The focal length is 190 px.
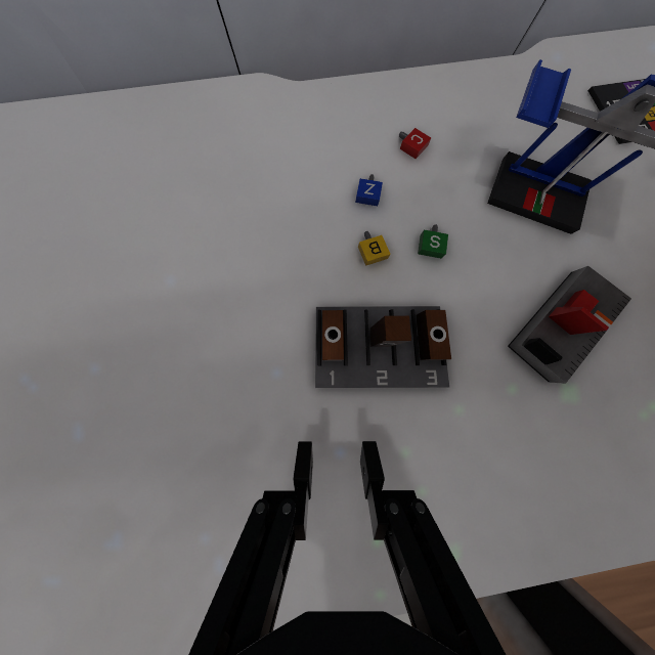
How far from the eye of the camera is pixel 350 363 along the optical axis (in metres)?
0.180

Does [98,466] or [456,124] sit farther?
[456,124]

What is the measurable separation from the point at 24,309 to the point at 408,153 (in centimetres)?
45.5

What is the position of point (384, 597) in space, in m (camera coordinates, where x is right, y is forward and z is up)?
(0.045, 0.153, -0.215)

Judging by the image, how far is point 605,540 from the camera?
160mm

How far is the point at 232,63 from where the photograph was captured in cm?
25.4

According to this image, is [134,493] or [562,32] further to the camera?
[562,32]

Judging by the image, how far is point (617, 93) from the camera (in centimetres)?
24.6

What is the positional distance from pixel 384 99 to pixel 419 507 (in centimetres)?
41.0

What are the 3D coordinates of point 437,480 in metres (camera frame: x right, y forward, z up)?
(0.097, 0.168, -0.135)

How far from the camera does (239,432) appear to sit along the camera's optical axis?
0.575 ft

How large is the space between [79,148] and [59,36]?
0.356ft

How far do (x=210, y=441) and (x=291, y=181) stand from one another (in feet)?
0.946

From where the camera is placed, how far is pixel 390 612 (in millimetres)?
151

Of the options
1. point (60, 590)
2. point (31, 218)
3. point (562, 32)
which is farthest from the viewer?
point (562, 32)

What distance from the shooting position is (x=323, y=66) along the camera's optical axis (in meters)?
0.267

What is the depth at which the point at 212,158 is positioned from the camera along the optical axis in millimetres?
233
